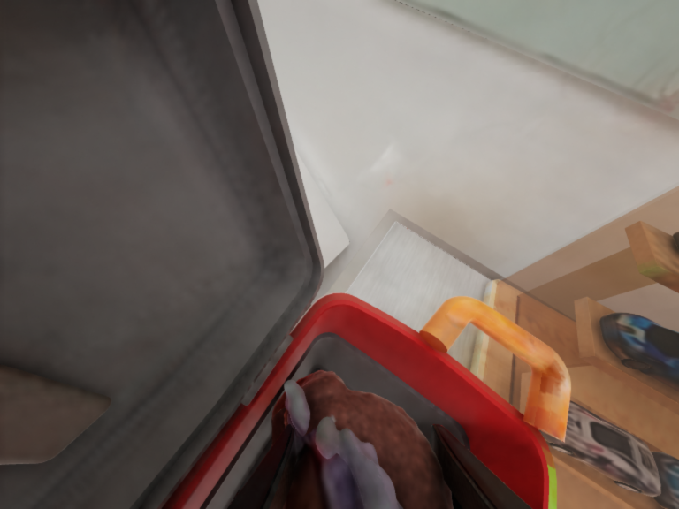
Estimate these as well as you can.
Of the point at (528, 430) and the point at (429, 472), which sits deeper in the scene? The point at (528, 430) is further away.
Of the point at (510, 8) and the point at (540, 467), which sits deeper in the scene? The point at (510, 8) is further away.
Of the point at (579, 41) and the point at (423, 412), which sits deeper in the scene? The point at (579, 41) is further away.
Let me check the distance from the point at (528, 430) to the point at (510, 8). It's about 34.6 cm.
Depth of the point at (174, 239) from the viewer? Depth: 6.6 cm.
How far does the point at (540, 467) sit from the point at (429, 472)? That's roughly 5.7 cm.
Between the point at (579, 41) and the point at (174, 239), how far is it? Around 36.7 cm, point to point.
